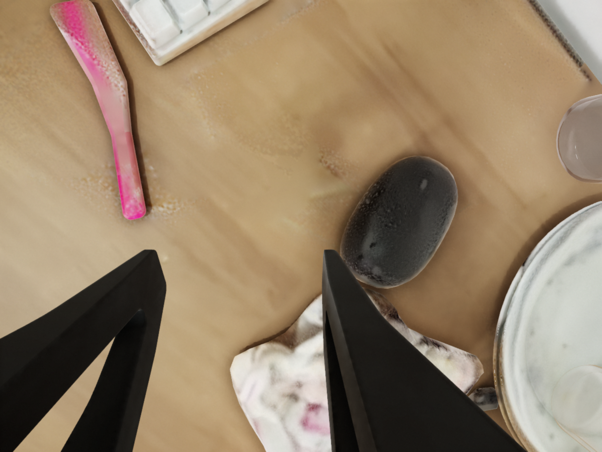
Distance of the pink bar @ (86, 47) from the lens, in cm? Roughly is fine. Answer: 24 cm
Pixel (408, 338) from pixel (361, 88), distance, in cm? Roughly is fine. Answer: 17 cm
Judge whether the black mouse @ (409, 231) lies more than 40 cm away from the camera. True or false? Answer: False
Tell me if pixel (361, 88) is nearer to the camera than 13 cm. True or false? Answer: False
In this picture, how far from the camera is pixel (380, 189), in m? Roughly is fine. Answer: 0.26 m
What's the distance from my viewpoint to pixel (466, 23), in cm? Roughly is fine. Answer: 29 cm
